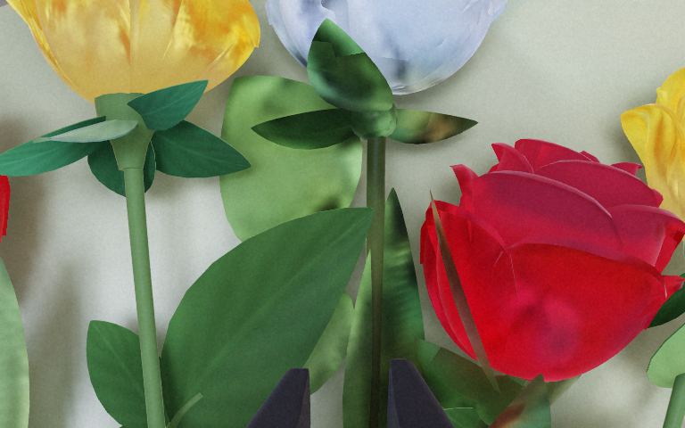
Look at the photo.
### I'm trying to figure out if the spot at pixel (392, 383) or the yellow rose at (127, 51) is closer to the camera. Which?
The spot at pixel (392, 383).

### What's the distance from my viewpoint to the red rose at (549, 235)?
13.5 centimeters.

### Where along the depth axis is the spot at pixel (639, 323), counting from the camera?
14.4 centimeters.

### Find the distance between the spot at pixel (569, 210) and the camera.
14.0 centimeters.

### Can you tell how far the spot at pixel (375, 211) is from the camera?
16.3 centimeters.

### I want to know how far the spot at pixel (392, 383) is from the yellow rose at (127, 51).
8.0 centimeters.

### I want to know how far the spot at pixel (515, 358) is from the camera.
14.7 centimeters.

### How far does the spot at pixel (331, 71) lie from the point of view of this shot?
14.5 centimeters.

